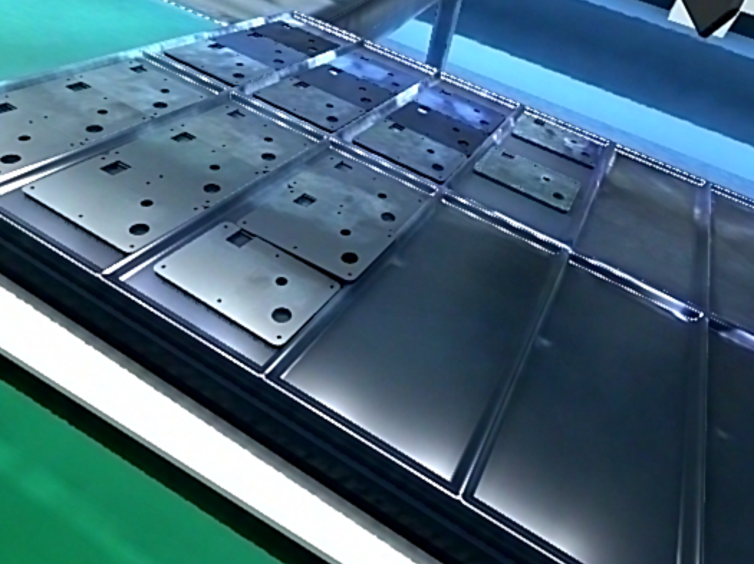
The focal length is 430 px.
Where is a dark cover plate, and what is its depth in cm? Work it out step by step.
Pixel: (537, 188)
Edge pixels: (481, 158), (573, 199)
Span in pixels = √((573 - 481)² + (199 - 158)²) = 101 px
Actual span ≈ 7.0 cm
Depth = focal length · actual span / span in pixels = 430 · 7.0 / 101 = 29.8 cm
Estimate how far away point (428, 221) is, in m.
0.253
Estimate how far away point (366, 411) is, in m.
0.167
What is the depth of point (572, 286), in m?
0.240
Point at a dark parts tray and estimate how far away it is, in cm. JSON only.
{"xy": [621, 495], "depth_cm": 16.4}
